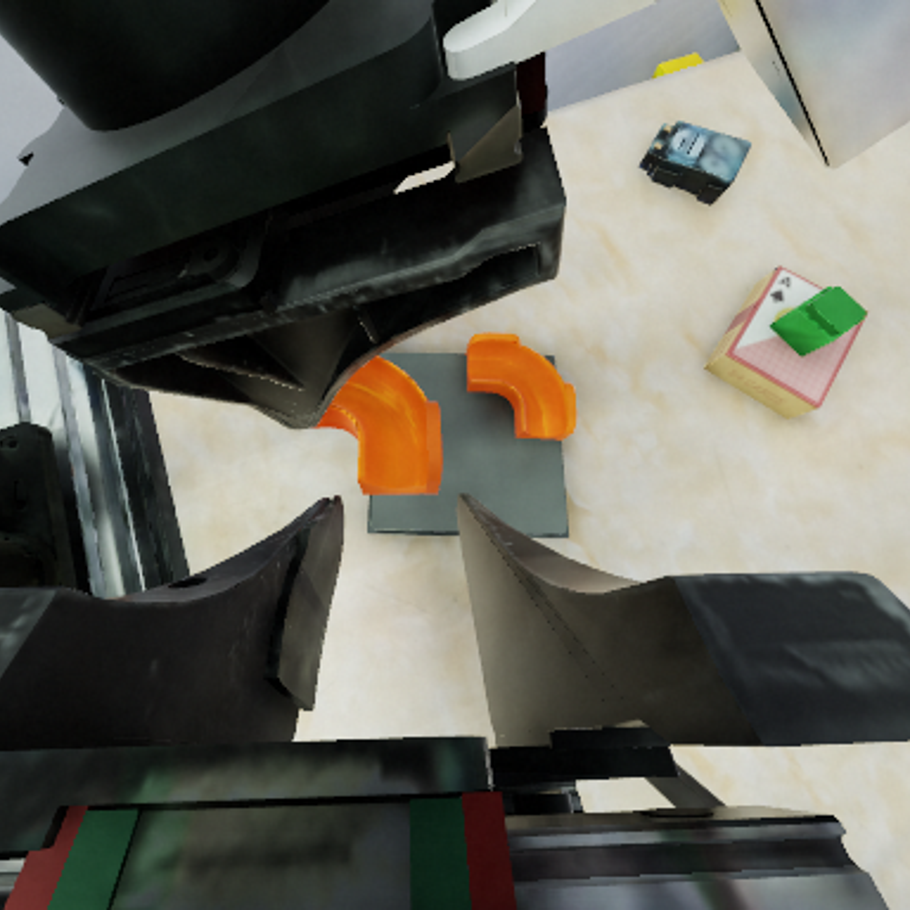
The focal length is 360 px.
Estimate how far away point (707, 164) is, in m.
0.290
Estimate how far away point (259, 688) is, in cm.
8.1
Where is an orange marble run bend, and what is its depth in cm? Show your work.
Pixel: (524, 368)
Edge pixels: (469, 339), (570, 435)
Size in pixels = √((570 − 469)² + (435 − 339)²) = 139 px
True size ≈ 8.9 cm
Depth = focal length × true size / size in pixels = 360 × 8.9 / 139 = 23.1 cm
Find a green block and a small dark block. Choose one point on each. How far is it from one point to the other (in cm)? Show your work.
Green block: at (837, 316), depth ≈ 22.7 cm
Small dark block: at (676, 162), depth ≈ 29.3 cm
Difference across the image ≈ 15.9 cm
Depth difference = 29.3 − 22.7 = 6.6 cm
Straight-line distance = √(difference across the image² + depth difference²) = √(15.9² + 6.6²) = 17.2 cm
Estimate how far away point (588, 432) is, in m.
0.256
